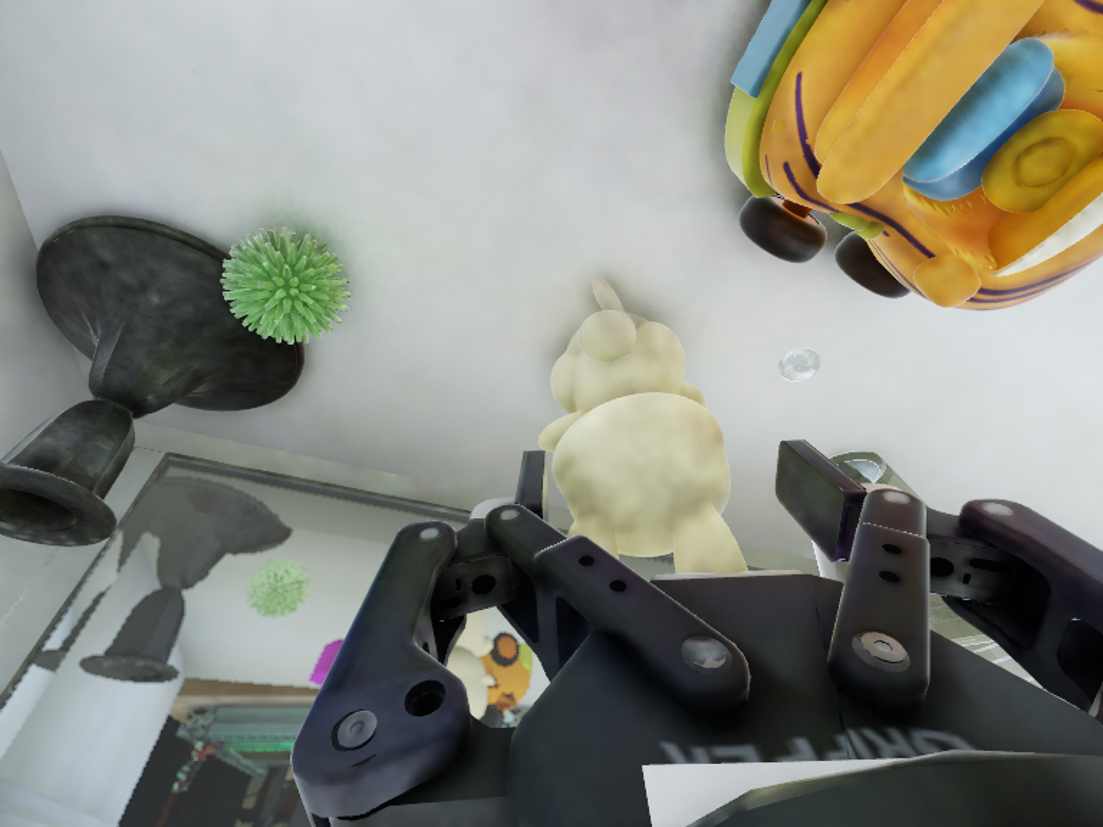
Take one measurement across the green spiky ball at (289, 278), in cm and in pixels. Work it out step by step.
Actual span ≈ 3.9 cm
Edges: (259, 334), (313, 237)
Apparent span = √((313 - 259)² + (334 - 237)²) = 111 px
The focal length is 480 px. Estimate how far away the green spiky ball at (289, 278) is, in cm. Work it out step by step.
Distance from the camera = focal length · actual span / apparent span = 480 · 3.9 / 111 = 16.9 cm
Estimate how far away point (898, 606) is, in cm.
7.6
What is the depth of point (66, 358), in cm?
20.8
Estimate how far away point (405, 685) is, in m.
0.072
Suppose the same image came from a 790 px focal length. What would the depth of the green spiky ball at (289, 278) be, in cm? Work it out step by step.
Distance from the camera = focal length · actual span / apparent span = 790 · 3.9 / 111 = 27.8 cm
